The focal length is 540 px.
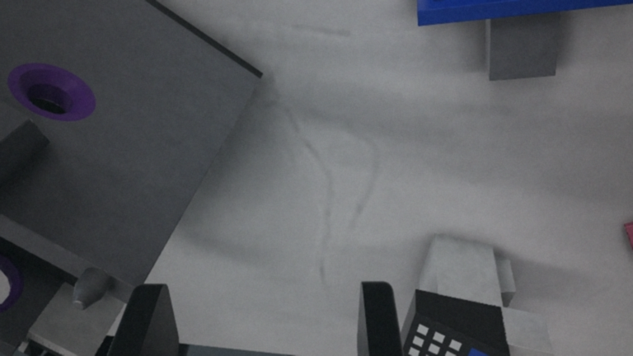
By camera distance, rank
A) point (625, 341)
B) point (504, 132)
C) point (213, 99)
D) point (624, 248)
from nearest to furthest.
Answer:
1. point (213, 99)
2. point (504, 132)
3. point (624, 248)
4. point (625, 341)

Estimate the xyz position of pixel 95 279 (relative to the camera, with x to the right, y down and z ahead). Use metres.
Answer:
(-0.052, 0.024, 0.125)

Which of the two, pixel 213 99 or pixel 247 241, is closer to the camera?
pixel 213 99

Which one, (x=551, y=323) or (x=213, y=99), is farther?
(x=551, y=323)

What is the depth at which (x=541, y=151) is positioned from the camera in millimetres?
240

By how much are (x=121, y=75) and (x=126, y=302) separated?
82mm

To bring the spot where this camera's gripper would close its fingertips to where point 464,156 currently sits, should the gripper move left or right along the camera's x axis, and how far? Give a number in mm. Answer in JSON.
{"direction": "right", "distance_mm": 79}

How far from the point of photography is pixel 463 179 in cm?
25.5

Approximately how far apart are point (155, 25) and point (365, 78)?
0.293 ft

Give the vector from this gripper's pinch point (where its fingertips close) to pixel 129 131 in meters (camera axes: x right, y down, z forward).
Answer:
(-0.046, -0.042, 0.047)

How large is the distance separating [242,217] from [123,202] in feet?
0.477

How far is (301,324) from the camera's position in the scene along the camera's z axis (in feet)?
1.086

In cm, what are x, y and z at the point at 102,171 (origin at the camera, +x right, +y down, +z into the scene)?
(-5.9, -0.2, 14.7)

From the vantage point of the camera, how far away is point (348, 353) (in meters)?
0.340

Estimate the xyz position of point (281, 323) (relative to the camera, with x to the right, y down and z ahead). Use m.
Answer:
(-0.022, 0.090, 0.333)

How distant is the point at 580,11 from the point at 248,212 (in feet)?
0.588

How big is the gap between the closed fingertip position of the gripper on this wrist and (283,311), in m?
0.217

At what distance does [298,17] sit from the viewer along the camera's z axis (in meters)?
0.222

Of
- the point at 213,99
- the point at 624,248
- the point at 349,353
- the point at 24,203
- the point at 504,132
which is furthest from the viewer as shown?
the point at 349,353

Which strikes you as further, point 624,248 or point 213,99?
point 624,248

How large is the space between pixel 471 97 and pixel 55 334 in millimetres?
198

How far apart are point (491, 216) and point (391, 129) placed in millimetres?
69

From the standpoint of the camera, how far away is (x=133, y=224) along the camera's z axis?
0.465 ft

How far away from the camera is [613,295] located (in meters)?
0.281

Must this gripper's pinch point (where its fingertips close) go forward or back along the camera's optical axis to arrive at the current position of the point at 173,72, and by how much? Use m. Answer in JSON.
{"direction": "forward", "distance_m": 0.081}

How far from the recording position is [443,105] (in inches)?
9.25

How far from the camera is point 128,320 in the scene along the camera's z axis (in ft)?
0.328
